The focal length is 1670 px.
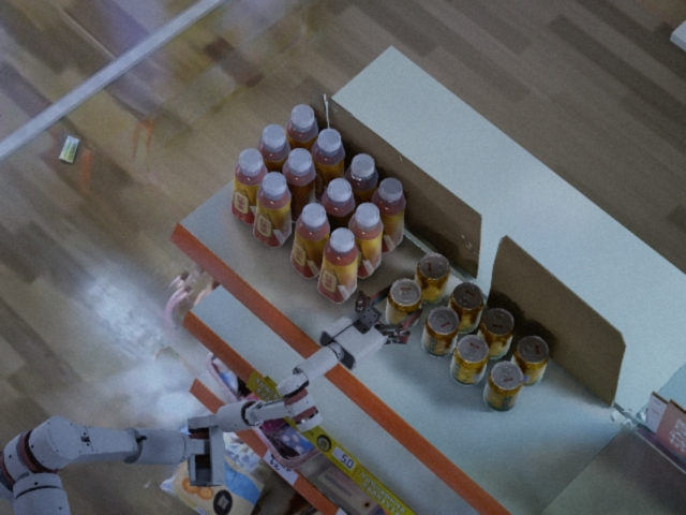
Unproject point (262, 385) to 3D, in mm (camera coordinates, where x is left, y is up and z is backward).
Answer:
(171, -270, -3527)

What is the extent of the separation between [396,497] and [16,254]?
1.745 metres

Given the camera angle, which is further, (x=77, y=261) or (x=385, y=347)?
(x=77, y=261)

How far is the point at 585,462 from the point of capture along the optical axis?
3059mm

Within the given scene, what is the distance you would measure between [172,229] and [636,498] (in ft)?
6.854

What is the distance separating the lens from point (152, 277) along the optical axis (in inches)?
184.90

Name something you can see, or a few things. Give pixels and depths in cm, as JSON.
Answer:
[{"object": "gold can", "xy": [532, 350], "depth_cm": 307.4}, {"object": "brown cardboard sheet", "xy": [510, 288], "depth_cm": 311.1}]

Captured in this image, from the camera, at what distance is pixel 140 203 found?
4.816 m

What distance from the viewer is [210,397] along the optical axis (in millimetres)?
3874

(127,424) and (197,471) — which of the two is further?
(127,424)

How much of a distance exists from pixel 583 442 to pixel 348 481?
2.670 ft

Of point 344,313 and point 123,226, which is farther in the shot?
point 123,226

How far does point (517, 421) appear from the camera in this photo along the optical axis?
309.6 centimetres

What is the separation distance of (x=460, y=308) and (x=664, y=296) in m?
0.419

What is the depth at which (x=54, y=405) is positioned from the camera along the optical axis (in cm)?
449.2

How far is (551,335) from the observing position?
10.206 feet

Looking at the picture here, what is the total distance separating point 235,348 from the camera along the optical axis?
355.9 centimetres

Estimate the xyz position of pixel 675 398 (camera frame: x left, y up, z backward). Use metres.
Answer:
(-0.623, -0.264, -3.132)
